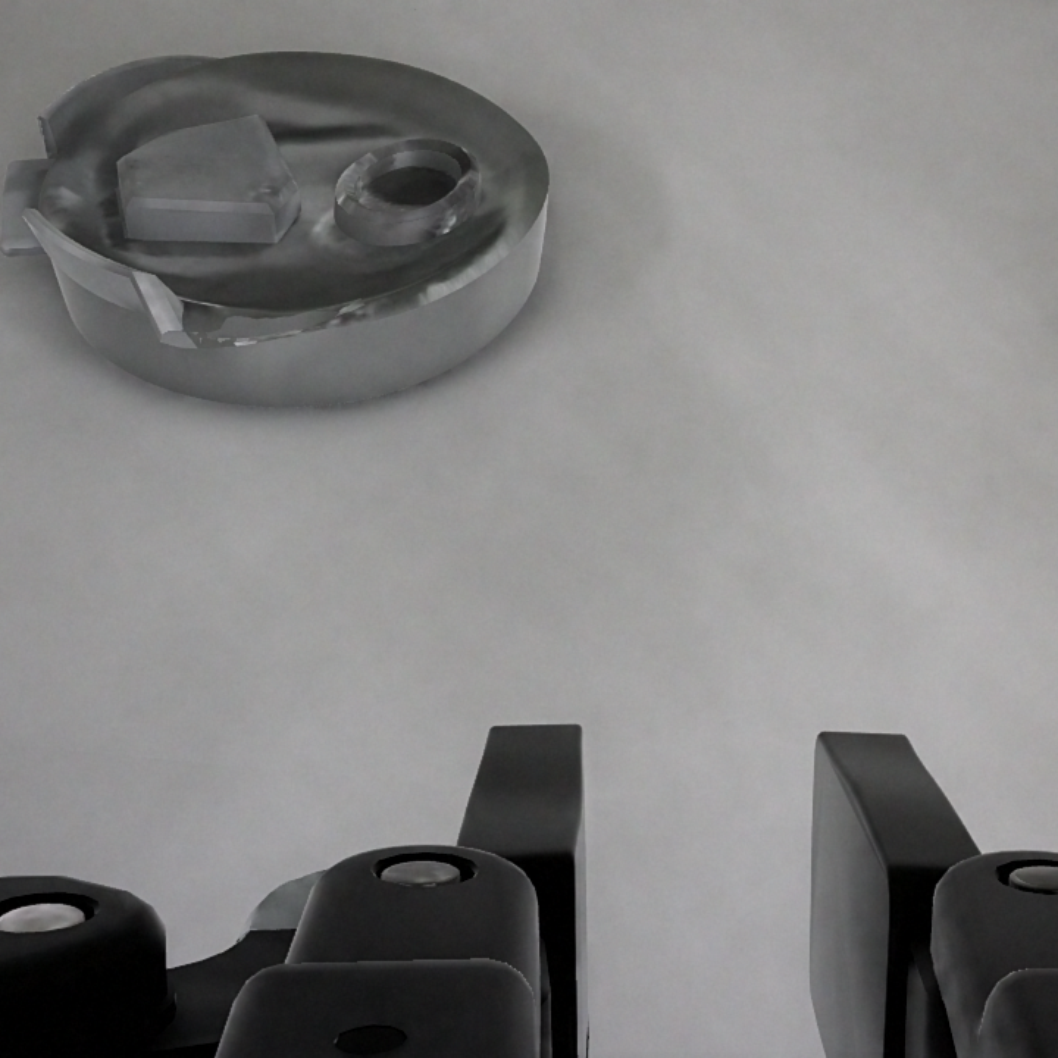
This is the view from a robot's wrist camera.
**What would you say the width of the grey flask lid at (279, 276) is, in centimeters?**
The grey flask lid at (279, 276) is approximately 9.0 centimeters in width.

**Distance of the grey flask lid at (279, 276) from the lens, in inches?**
The grey flask lid at (279, 276) lies at roughly 11.4 inches from the camera.

